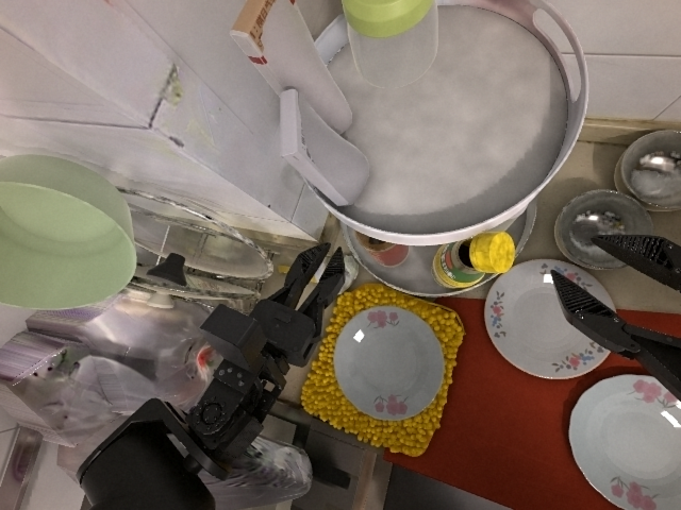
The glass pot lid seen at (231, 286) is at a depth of 60.6 cm.
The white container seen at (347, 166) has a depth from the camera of 26.8 cm.
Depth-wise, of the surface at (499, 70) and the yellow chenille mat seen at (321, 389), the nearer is the surface at (499, 70).
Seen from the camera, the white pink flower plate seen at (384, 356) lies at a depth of 53.6 cm.
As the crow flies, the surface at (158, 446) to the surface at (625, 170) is 70.0 cm.
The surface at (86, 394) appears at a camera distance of 49.1 cm.
